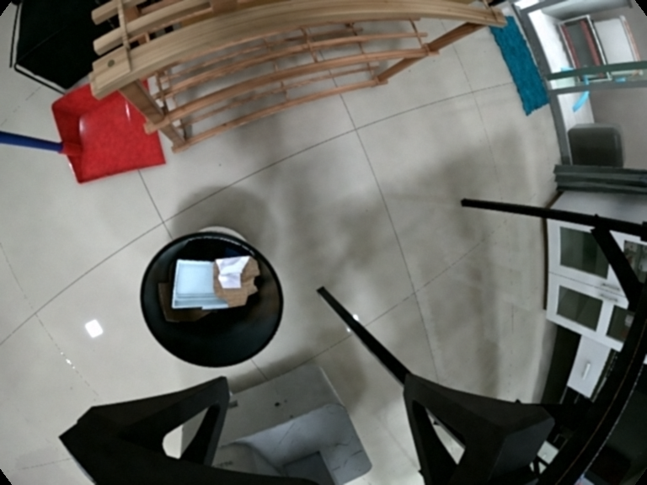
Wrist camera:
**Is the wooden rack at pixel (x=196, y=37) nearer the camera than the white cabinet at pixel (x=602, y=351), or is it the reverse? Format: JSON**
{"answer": "wooden rack"}

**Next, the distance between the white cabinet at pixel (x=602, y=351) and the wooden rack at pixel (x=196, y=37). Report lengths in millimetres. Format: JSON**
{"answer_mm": 2158}

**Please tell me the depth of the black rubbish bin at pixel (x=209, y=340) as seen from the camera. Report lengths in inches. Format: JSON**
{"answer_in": 20.9}

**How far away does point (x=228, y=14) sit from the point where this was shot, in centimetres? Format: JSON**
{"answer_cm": 18.8}

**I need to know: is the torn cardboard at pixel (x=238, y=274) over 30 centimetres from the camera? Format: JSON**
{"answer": true}

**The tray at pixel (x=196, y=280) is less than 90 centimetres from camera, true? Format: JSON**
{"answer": true}

